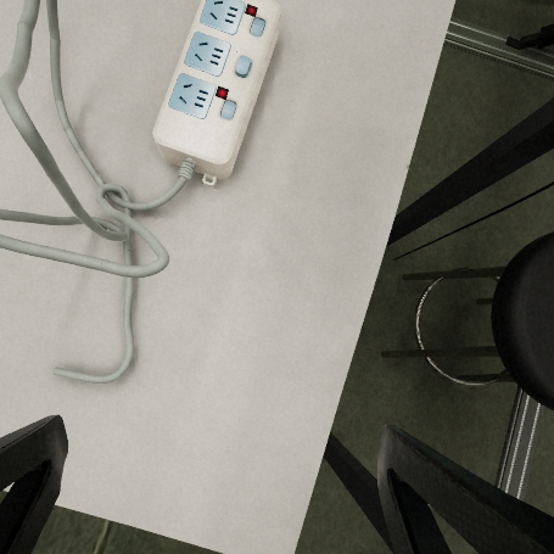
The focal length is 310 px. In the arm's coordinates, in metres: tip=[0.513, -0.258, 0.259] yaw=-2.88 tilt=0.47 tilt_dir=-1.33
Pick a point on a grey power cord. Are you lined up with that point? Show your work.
Grey power cord: at (7, 79)
Going straight down, the gripper lands at: (231, 369)
Offset right in the picture ≈ -0.106 m
Offset up in the picture ≈ 0.142 m
Picture right, in the arm's axes = (cos(yaw), sin(yaw)) = (cos(-2.88), sin(-2.88)) = (-0.966, -0.259)
Picture up, in the arm's axes = (-sin(yaw), cos(yaw)) = (0.259, -0.966)
Move = offset right × picture right + offset up × picture up = -0.106 × (-0.966, -0.259) + 0.142 × (0.259, -0.966) = (0.139, -0.110) m
Goal = tip + move = (0.513, -0.258) + (0.139, -0.110) = (0.652, -0.368) m
Length of the move = √(0.139² + (-0.110)²) = 0.177 m
Lined up (within 0.02 m)? 0.177 ≥ 0.02, so no
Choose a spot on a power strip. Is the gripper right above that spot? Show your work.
Power strip: at (199, 93)
Going straight down, the gripper lands at: (231, 369)
Offset right in the picture ≈ -0.039 m
Offset up in the picture ≈ 0.239 m
Picture right, in the arm's axes = (cos(yaw), sin(yaw)) = (cos(-2.88), sin(-2.88)) = (-0.966, -0.259)
Picture up, in the arm's axes = (-sin(yaw), cos(yaw)) = (0.259, -0.966)
Move = offset right × picture right + offset up × picture up = -0.039 × (-0.966, -0.259) + 0.239 × (0.259, -0.966) = (0.100, -0.221) m
Goal = tip + move = (0.513, -0.258) + (0.100, -0.221) = (0.613, -0.479) m
Length of the move = √(0.100² + (-0.221)²) = 0.243 m
Lined up (within 0.02 m)? 0.243 ≥ 0.02, so no
